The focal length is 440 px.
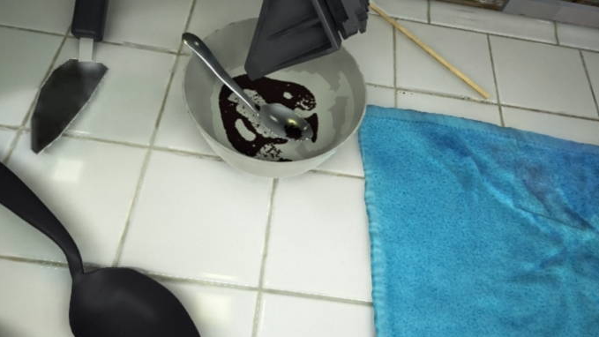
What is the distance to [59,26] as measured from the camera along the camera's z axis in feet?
1.429

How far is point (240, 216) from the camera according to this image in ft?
1.196

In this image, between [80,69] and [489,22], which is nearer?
[80,69]

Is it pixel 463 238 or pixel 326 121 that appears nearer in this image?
pixel 463 238

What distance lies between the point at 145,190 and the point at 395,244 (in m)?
0.211

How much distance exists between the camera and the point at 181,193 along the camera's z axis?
1.205 ft

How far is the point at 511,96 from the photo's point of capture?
47.1 cm

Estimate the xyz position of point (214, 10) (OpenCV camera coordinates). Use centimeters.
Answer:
(-9.1, -16.9, 47.4)

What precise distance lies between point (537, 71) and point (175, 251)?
1.403 ft

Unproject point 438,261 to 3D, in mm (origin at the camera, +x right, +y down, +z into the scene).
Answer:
(114, 76, 365)

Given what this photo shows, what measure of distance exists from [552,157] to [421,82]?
0.147 m

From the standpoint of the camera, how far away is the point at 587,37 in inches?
20.98

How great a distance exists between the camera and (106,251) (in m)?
0.336

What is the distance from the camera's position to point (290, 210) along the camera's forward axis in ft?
1.225

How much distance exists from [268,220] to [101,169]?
14.6 centimetres

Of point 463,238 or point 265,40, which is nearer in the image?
point 265,40

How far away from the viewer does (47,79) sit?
39.8 cm

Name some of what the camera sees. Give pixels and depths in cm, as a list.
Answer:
- black serving spoon (107,297): 31.4 cm
- metal spoon (295,131): 39.6 cm
- pie server (55,97): 38.8 cm
- wooden chopstick (382,13): 50.0 cm
